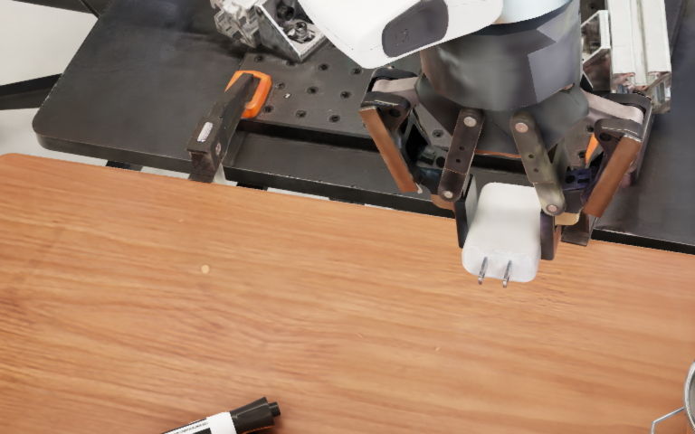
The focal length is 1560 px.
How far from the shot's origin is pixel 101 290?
3.329 feet

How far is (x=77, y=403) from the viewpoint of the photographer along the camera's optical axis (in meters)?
0.955

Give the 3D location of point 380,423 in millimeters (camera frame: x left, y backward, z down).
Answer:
(-19, -919, 122)

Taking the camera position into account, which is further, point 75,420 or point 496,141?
point 75,420

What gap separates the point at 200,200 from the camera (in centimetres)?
105.9

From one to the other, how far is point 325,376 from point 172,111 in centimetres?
29.3

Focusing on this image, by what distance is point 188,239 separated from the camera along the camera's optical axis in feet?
3.400

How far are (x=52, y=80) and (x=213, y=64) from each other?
106.8 cm

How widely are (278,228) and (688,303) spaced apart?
270mm

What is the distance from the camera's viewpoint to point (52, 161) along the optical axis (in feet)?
3.614

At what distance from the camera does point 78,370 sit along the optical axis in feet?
3.192

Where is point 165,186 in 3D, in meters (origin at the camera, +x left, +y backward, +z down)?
(0.125, -1.072, -0.021)

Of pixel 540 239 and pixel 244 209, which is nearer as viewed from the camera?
pixel 540 239

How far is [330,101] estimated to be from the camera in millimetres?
1121

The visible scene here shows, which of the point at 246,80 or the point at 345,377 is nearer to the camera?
the point at 345,377

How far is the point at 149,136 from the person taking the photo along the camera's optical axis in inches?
44.76

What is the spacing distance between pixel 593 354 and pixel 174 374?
255 millimetres
